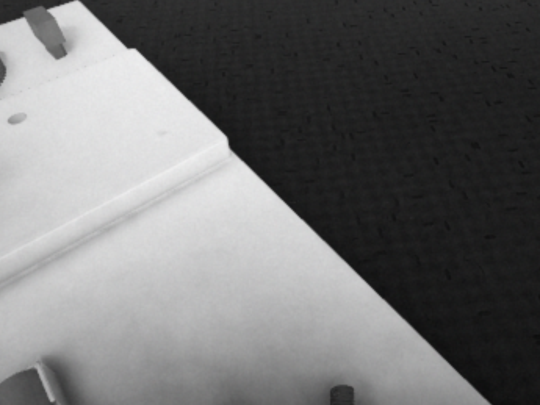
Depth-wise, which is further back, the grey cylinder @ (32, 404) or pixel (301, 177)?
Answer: Pixel (301, 177)
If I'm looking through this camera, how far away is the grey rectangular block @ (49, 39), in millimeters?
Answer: 286 millimeters
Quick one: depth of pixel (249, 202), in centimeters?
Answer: 21 centimeters
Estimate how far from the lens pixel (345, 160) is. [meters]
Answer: 0.23 meters
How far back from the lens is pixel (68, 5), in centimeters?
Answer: 34 centimeters
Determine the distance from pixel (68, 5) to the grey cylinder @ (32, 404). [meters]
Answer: 0.30 meters
